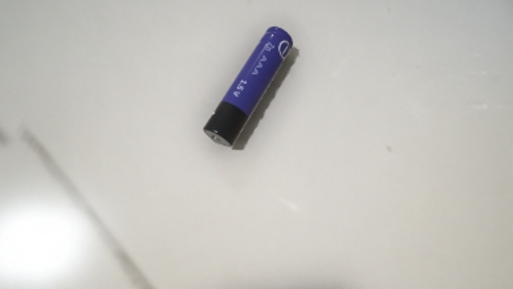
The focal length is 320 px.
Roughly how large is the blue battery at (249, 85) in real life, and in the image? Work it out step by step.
Physical size ~ 4.3 cm
Opposite edges: (214, 142), (284, 30)
Size in pixels = sqrt((284 - 214)**2 + (142 - 30)**2) = 132 px
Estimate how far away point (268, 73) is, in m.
0.10
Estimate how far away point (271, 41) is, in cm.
10.4
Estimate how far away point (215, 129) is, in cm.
9.4
